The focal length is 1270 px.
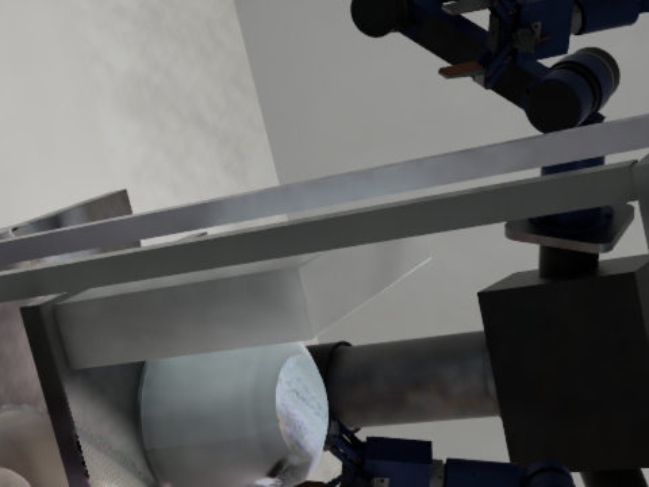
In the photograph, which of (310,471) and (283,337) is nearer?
(283,337)

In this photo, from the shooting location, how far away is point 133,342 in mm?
1126

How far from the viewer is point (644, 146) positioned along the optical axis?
1144 millimetres

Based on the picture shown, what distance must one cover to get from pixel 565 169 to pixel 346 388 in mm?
524

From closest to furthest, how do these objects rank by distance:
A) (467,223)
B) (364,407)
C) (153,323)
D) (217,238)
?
(467,223) → (217,238) → (153,323) → (364,407)

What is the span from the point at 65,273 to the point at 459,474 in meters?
0.632

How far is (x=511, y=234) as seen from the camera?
1894 millimetres

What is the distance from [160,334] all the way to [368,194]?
0.280m

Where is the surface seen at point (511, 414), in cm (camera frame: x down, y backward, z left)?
(26.1, -194.4, -28.5)

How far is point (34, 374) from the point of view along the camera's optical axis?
1.583 metres

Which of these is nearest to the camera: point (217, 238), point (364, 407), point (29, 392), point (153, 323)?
point (217, 238)

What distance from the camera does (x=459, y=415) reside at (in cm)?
203.6

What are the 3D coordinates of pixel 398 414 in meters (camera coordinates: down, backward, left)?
(0.278, -2.069, -0.120)

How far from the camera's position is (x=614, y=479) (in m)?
1.931

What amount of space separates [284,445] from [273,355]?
0.088 metres

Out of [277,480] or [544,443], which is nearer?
[277,480]

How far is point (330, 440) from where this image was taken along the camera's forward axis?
1.523 meters

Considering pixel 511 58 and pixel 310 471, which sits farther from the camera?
pixel 511 58

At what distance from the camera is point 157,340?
111.4cm

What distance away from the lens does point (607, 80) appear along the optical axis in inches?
71.84

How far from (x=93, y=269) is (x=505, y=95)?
0.862 m

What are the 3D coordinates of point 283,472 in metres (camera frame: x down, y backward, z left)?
(0.222, -1.230, 0.040)

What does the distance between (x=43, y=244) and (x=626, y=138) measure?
684 millimetres
